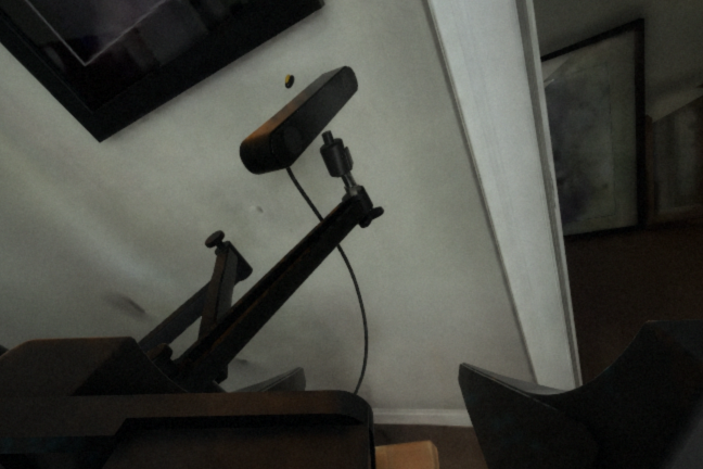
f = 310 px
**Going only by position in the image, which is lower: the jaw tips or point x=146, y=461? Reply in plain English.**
In the image, point x=146, y=461 appears lower than the jaw tips.

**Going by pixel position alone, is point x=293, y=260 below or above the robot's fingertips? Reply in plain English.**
Point x=293, y=260 appears above the robot's fingertips in the image.

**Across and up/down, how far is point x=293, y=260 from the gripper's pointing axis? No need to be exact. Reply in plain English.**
To line the gripper up with point x=293, y=260 in its own frame, it should move 3 inches to the left and 1 inch down.

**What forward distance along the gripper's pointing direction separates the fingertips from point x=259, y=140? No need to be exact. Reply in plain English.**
I'd say 5 inches.

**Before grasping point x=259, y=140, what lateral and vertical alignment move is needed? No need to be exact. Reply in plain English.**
3 inches to the left and 4 inches up in the gripper frame.

